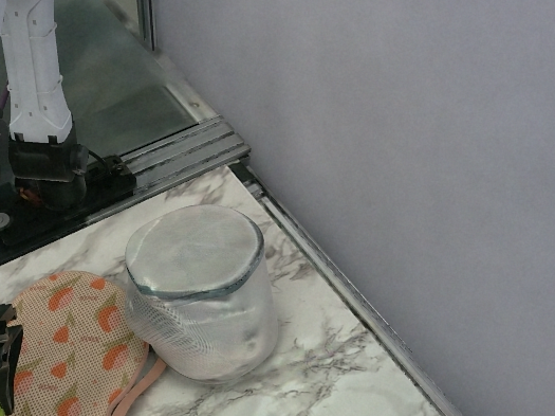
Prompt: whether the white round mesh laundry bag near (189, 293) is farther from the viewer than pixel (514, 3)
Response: Yes.

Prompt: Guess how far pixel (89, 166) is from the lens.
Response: ~897 millimeters.

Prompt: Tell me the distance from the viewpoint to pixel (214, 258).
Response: ~678 millimeters.

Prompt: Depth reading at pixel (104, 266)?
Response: ~817 millimeters.

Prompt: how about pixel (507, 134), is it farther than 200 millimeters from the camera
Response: Yes.

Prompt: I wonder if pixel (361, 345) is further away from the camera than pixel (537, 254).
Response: Yes.

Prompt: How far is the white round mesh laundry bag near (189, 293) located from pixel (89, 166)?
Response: ~353 millimeters.

